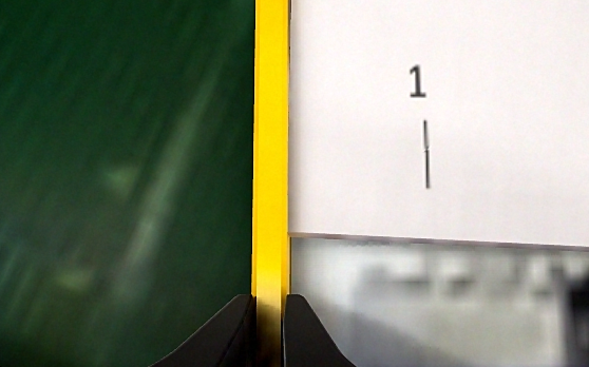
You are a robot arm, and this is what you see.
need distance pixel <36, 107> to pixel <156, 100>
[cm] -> 3.4
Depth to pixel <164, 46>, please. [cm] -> 17.7
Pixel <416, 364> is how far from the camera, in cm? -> 12.5
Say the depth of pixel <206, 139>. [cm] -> 17.2
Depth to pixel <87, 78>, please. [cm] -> 17.6
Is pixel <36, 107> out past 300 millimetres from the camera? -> no
